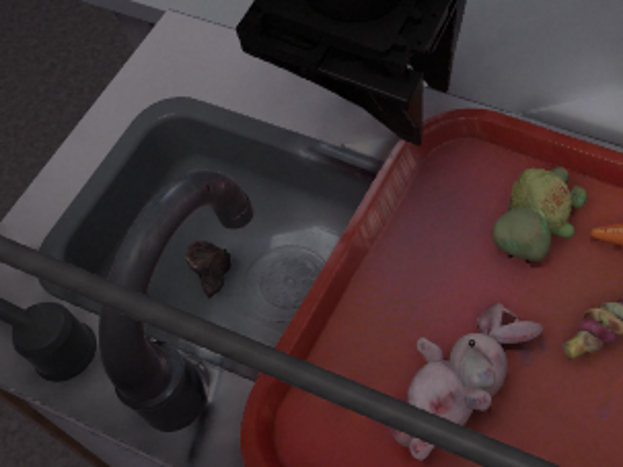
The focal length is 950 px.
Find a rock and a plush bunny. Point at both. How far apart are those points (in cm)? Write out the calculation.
Rock: pixel (200, 256), depth ≈ 69.2 cm
Plush bunny: pixel (486, 377), depth ≈ 55.0 cm
Difference across the image ≈ 21.1 cm
Depth difference = 69.2 - 55.0 = 14.2 cm
Straight-line distance = sqrt(difference across the image^2 + depth difference^2) = sqrt(21.1^2 + 14.2^2) = 25.4 cm
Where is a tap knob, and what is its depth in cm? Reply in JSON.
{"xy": [64, 358], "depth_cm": 59.8}
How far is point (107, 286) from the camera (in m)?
0.337
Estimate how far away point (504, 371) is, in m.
0.568
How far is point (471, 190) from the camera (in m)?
0.664
